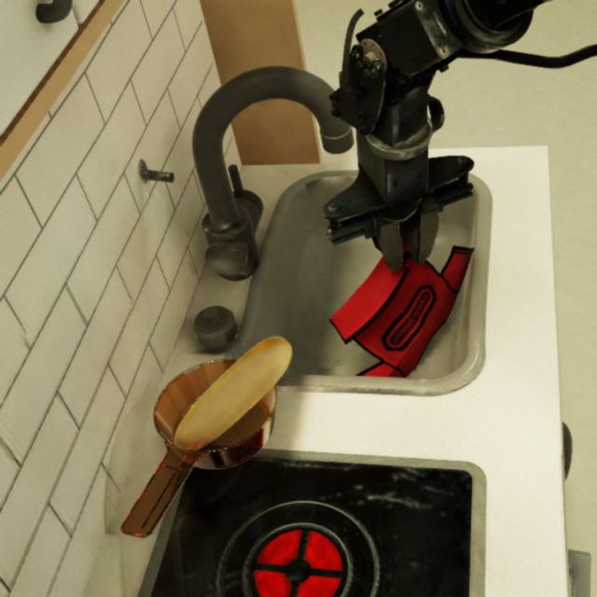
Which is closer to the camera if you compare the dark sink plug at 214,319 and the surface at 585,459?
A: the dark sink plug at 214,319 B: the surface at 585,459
A: the dark sink plug at 214,319
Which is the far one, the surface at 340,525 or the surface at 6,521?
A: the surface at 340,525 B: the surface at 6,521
A: the surface at 340,525
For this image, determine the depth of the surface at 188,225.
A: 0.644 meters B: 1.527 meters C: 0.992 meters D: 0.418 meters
A: 0.644 meters
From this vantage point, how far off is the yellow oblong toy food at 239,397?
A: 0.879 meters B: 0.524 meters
B: 0.524 meters
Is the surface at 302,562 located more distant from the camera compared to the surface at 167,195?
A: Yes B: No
B: No
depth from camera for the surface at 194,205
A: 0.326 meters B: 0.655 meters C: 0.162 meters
B: 0.655 meters
